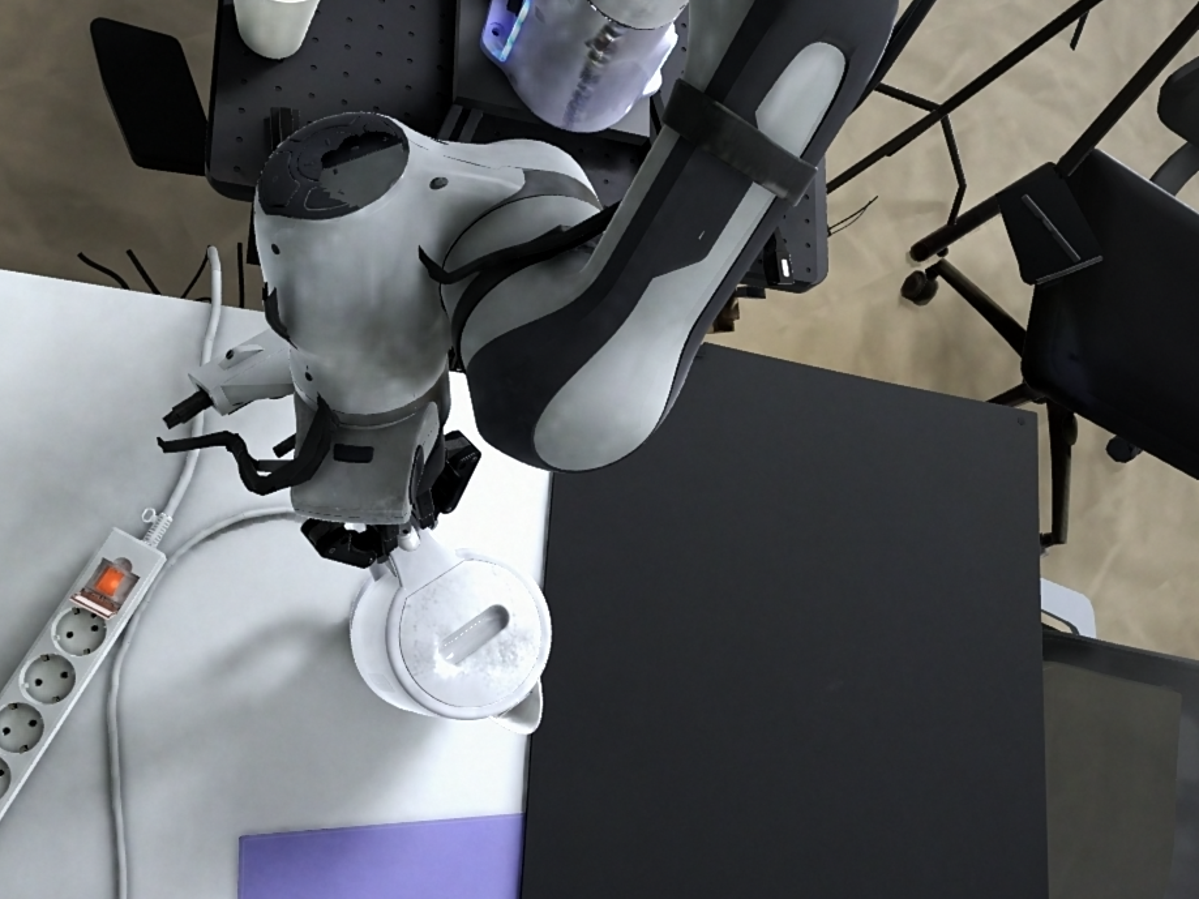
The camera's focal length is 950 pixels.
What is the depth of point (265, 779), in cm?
81.8
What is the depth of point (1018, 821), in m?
1.046
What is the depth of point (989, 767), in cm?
104.5
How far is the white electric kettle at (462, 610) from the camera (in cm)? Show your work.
Real size ~ 12.2 cm
Edge pixels: (434, 716), (479, 548)
Apparent size = sqrt((479 - 434)**2 + (716 - 548)**2) = 174 px
Depth = focal length * real size / apparent size = 950 * 12.2 / 174 = 66.6 cm
